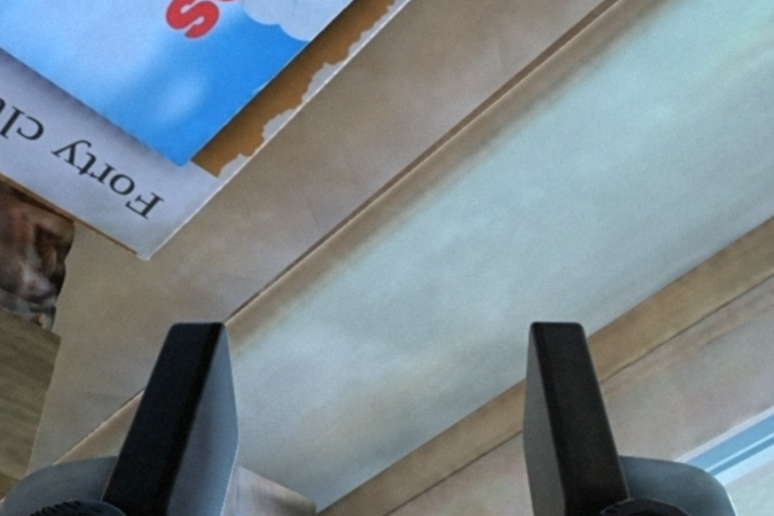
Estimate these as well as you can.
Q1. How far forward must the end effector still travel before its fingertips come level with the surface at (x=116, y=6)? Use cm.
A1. 13.2

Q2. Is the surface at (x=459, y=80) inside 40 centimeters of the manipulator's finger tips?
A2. Yes

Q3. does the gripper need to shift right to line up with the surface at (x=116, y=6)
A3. No

